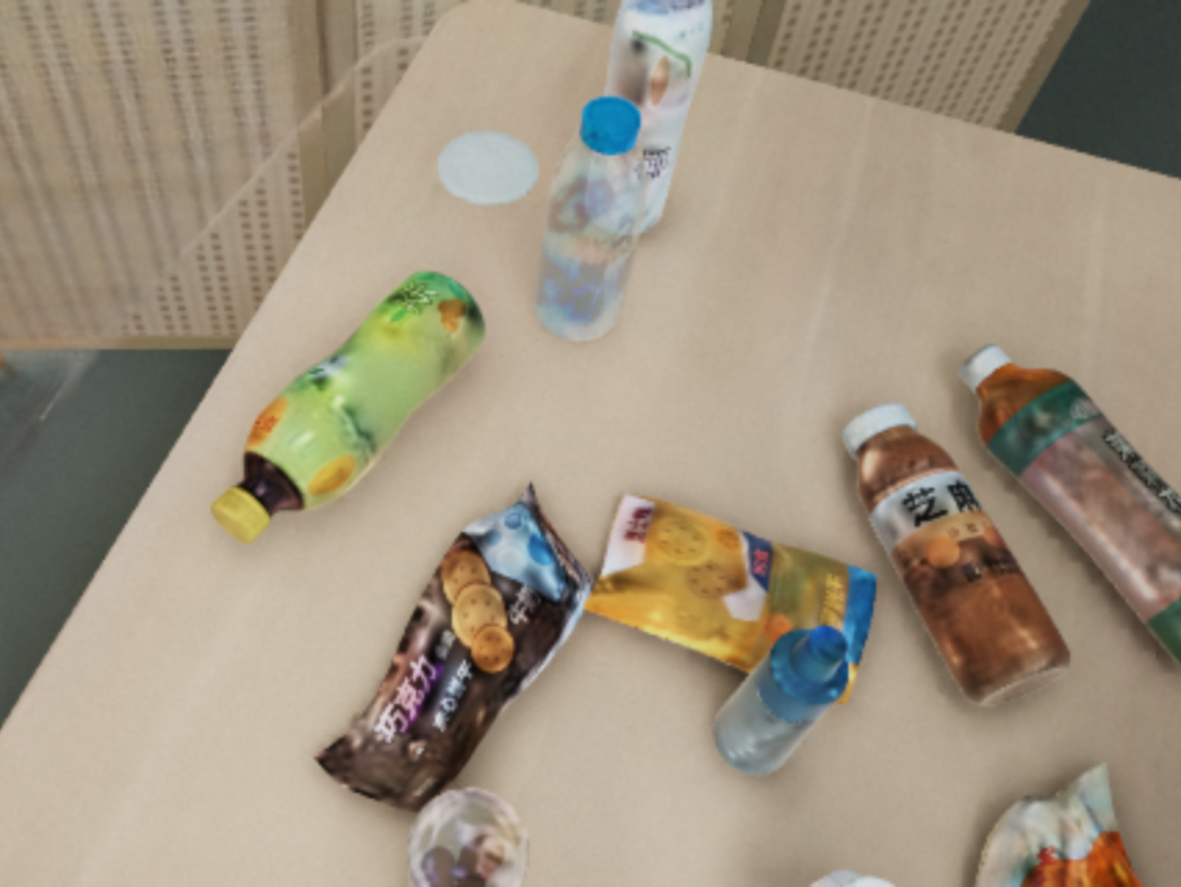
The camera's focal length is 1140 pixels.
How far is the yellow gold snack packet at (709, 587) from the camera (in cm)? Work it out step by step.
Physical size ≈ 15.4 cm
Edge pixels: (607, 552), (864, 641)
Size in the image = √((864 − 607)² + (641 − 552)²) = 272 px
Distance = focal length × physical size ÷ size in the image = 1140 × 15.4 ÷ 272 = 64.5 cm
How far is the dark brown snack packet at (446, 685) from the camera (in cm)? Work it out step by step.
Physical size ≈ 18.7 cm
Edge pixels: (372, 798), (552, 527)
Size in the image = √((552 − 372)² + (798 − 527)²) = 325 px
Distance = focal length × physical size ÷ size in the image = 1140 × 18.7 ÷ 325 = 65.6 cm
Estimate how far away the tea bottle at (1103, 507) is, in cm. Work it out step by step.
Physical size ≈ 5.8 cm
Edge pixels: (1073, 535), (1150, 466)
Size in the image = √((1150 − 1073)² + (535 − 466)²) = 103 px
Distance = focal length × physical size ÷ size in the image = 1140 × 5.8 ÷ 103 = 64.2 cm
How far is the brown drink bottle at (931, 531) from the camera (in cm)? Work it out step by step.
Physical size ≈ 16.7 cm
Edge pixels: (874, 435), (1029, 692)
Size in the image = √((1029 − 874)² + (692 − 435)²) = 300 px
Distance = focal length × physical size ÷ size in the image = 1140 × 16.7 ÷ 300 = 63.5 cm
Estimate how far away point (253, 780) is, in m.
0.61
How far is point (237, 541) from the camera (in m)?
0.68
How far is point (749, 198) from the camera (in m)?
0.85
